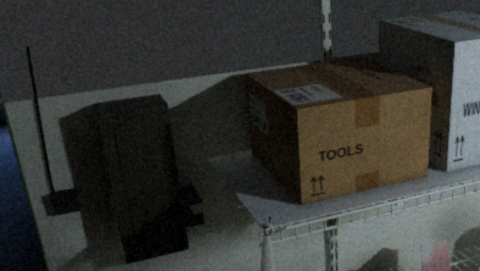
The box @ (334, 111) sits 0.970 m from the camera.
Edge to edge, the box @ (334, 111) spans 0.349 m.
